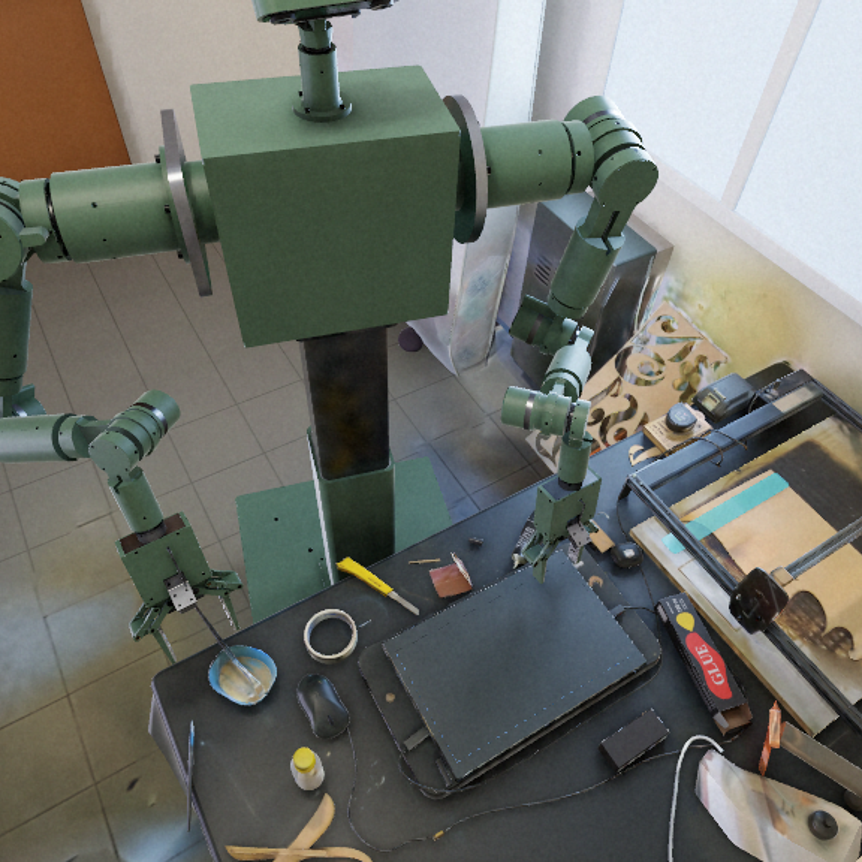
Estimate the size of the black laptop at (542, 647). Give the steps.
Real size ≈ 40.0 cm
Edge pixels: (417, 713), (622, 606)
Size in pixels = sqrt((622 - 417)^2 + (713 - 606)^2) = 231 px
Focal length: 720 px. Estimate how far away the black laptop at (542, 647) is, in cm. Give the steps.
Distance = focal length * real size / size in pixels = 720 * 40.0 / 231 = 124.7 cm
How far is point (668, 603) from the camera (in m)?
1.262
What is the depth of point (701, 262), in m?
1.868
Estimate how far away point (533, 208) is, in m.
2.409
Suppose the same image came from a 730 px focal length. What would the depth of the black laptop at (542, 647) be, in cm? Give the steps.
Distance = focal length * real size / size in pixels = 730 * 40.0 / 231 = 126.4 cm
